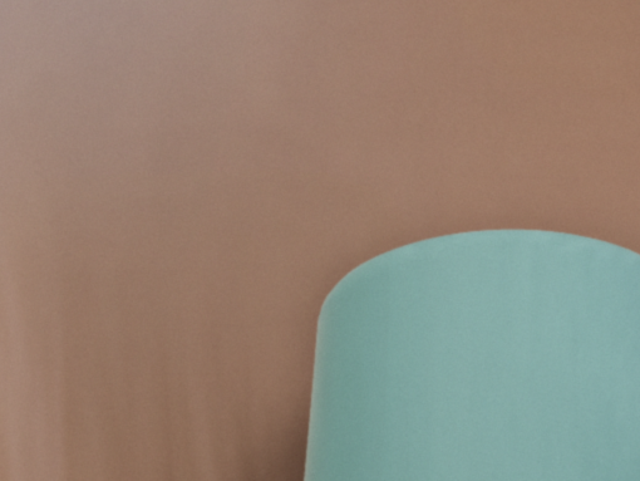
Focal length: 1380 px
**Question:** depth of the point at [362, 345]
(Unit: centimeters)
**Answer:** 13.5

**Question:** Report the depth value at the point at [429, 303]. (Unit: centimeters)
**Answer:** 13.1

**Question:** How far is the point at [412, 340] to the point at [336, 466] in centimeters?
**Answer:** 1.4

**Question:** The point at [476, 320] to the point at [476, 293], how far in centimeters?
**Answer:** 0.3

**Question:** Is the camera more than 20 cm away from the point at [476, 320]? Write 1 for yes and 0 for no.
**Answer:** 0

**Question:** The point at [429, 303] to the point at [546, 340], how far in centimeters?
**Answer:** 1.2

